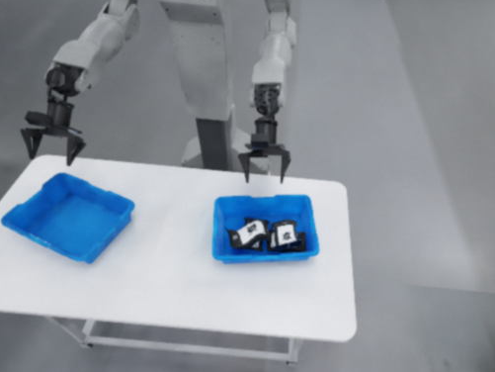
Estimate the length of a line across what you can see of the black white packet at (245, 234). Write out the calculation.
Actual size ≈ 12.5 cm
Opposite edges: (229, 238), (268, 231)
Apparent size = sqrt((268 - 229)^2 + (238 - 231)^2) = 40 px
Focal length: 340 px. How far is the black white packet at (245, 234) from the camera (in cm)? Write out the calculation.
Distance = focal length * actual size / apparent size = 340 * 12.5 / 40 = 106.2 cm
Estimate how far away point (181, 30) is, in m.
1.136
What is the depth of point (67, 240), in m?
1.063
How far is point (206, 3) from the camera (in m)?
1.012
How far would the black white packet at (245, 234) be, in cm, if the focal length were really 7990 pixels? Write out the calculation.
Distance = focal length * actual size / apparent size = 7990 * 12.5 / 40 = 2496.9 cm
